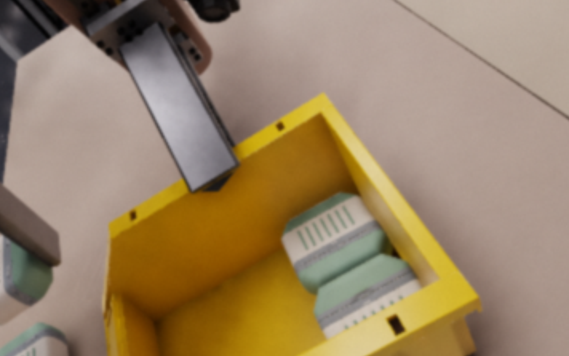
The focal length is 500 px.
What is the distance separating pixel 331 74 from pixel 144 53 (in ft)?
0.543

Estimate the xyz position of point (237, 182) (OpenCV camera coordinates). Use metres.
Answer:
(-0.023, 0.002, 0.240)

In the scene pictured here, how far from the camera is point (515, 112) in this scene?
0.286m

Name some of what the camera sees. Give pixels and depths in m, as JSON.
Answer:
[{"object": "closed case", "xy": [34, 353], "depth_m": 0.291}]

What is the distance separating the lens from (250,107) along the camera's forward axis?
387mm

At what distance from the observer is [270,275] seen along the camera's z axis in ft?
0.907

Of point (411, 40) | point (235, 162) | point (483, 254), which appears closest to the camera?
point (235, 162)

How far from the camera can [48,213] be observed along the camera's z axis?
41.5 cm

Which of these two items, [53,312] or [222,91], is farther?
[222,91]

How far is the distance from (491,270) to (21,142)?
0.474 metres

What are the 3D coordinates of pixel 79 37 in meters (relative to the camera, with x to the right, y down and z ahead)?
(-0.271, -0.185, 0.633)

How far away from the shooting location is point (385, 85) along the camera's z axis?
34.0cm

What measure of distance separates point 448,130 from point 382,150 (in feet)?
0.124

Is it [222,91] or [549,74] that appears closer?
[549,74]

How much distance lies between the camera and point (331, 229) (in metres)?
0.251

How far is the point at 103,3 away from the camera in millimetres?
230

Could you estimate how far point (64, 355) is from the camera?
0.300 metres

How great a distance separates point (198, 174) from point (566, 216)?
0.166m
